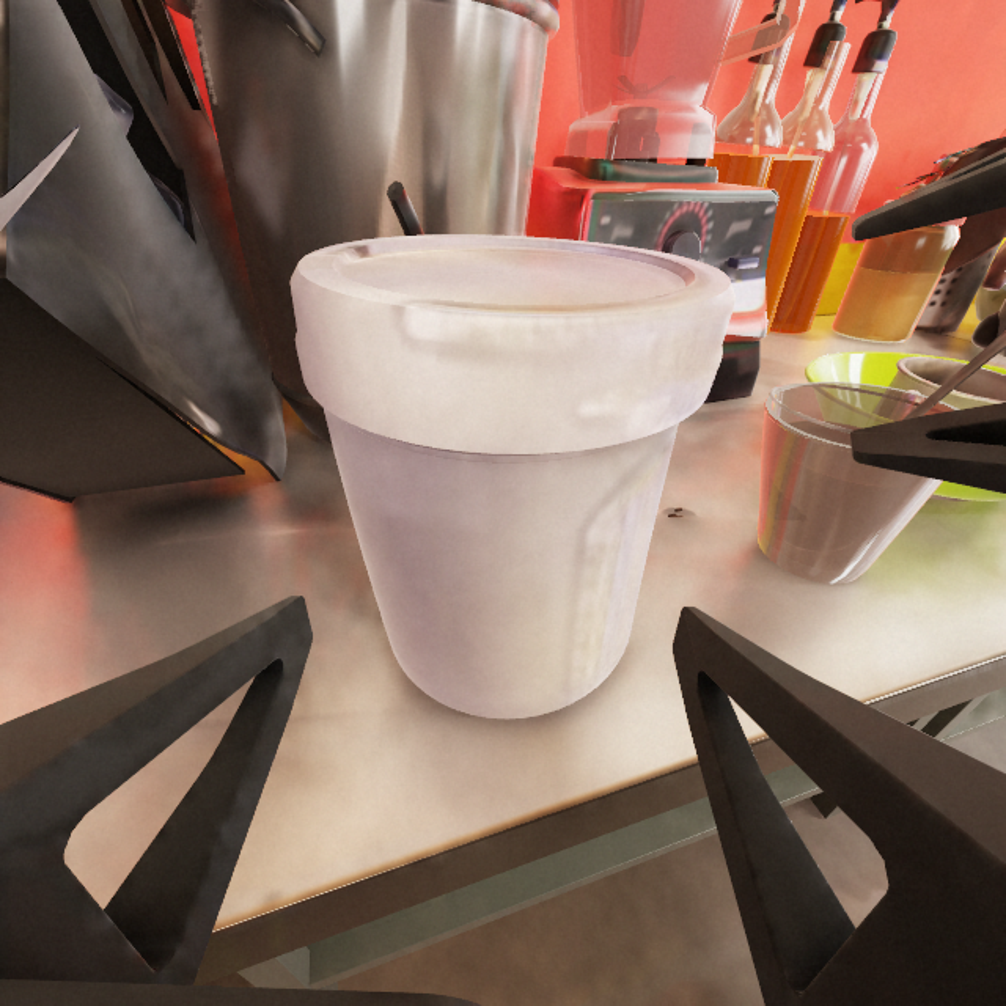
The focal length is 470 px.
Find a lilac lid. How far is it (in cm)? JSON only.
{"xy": [420, 367], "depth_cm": 9.6}
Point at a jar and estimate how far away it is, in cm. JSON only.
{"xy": [887, 315], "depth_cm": 56.7}
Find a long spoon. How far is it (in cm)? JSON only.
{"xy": [962, 374], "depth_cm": 21.1}
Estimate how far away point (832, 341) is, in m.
0.59
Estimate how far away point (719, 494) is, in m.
0.30
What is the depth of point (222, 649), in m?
0.08
